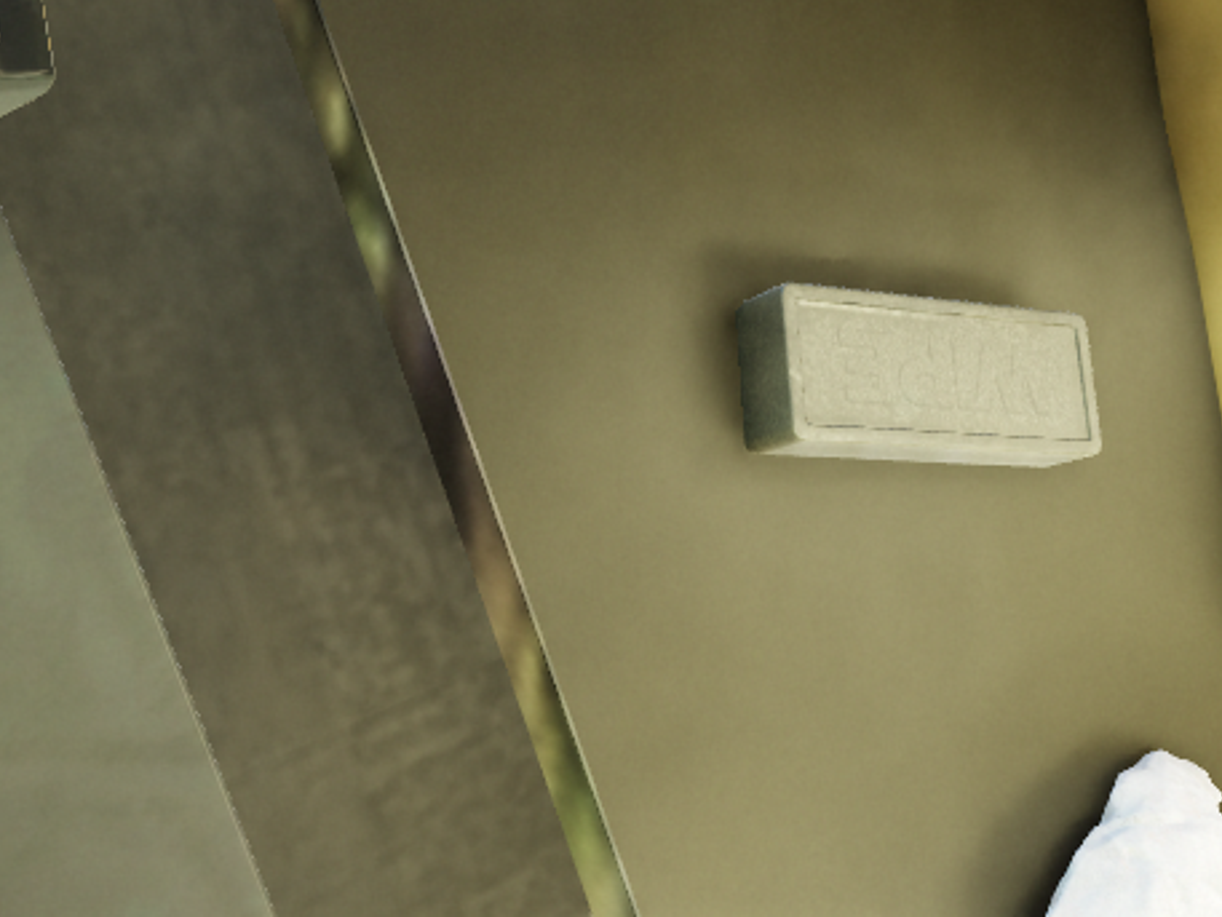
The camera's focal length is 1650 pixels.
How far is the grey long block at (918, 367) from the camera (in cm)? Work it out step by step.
True span ≈ 5.4 cm
Edges: (914, 462), (922, 296)
Apparent span = √((922 − 914)² + (462 − 296)²) = 166 px
Depth = focal length × true span / apparent span = 1650 × 5.4 / 166 = 53.7 cm
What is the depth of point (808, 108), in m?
0.566
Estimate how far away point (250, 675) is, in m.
1.119
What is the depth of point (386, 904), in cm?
113.2
